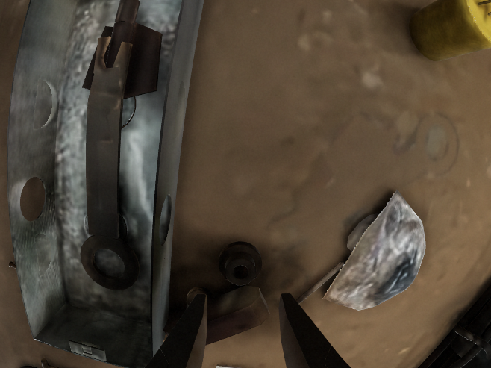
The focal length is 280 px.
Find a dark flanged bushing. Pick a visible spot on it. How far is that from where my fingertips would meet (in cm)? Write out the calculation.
Where the fingertips would meet: at (243, 301), depth ≈ 11.8 cm
Dark flanged bushing: at (238, 248), depth ≈ 15.4 cm
Forward = object depth - fingertip depth = 15.4 - 11.8 = 3.6 cm
Right of the fingertips ≈ -0.2 cm
Down from the fingertips ≈ -1.8 cm
Total distance = √(forward² + right² + down²) = √(3.6² + (-0.2)² + (-1.8)²) = 4.0 cm
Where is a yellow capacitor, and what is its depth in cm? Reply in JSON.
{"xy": [463, 30], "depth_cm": 8.6}
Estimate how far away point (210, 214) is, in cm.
15.6
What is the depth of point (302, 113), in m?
0.142
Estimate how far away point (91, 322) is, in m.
0.160
